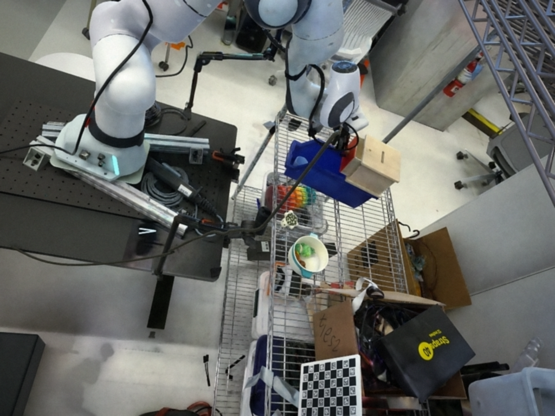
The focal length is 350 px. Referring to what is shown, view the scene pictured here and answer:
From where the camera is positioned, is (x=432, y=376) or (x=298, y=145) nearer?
(x=432, y=376)

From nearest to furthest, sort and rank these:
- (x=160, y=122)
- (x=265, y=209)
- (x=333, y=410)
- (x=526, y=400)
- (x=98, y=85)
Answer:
(x=265, y=209)
(x=98, y=85)
(x=333, y=410)
(x=526, y=400)
(x=160, y=122)

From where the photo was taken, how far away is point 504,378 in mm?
955

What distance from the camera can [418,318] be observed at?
91.8cm

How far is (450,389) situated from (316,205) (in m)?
1.134

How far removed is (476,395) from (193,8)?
4.065 feet

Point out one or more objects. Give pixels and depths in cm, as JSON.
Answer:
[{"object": "black box", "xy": [423, 361], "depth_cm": 83.5}, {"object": "pale plastic strip", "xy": [286, 393], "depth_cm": 93.0}, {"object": "wooden box", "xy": [377, 163], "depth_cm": 116.8}]

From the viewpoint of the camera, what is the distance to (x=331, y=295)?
4.445 feet

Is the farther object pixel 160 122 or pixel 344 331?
pixel 160 122

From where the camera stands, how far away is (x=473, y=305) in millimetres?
1701

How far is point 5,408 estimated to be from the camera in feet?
3.549

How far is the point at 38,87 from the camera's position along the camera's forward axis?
3.445ft

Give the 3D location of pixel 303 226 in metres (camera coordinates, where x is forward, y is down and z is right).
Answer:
(1.797, 0.094, 0.134)

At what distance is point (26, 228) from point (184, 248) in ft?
1.259

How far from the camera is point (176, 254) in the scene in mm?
968

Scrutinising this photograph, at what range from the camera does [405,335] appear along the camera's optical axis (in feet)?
2.833

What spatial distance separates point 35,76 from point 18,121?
0.628 ft

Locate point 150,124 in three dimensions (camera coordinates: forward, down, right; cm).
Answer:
(111.5, -27.0, -40.9)
